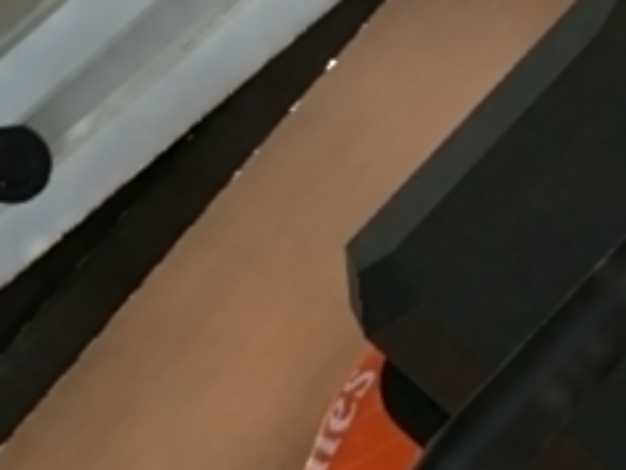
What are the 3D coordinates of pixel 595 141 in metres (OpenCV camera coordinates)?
(0.027, -0.009, 0.376)

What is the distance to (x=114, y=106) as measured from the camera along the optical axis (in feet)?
1.450

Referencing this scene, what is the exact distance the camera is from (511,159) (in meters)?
0.379

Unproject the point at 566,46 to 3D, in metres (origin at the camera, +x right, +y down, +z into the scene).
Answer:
(0.025, -0.018, 0.384)

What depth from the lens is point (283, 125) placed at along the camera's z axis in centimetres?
49.7

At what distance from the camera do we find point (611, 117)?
376 millimetres

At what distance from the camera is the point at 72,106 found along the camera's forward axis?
447mm

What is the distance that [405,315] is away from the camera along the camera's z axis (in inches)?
14.97

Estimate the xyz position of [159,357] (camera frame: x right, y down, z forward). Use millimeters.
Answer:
(-19, 15, 481)

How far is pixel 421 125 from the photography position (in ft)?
1.663

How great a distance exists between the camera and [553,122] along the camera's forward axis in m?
0.378

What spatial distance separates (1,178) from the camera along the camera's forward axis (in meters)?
0.445
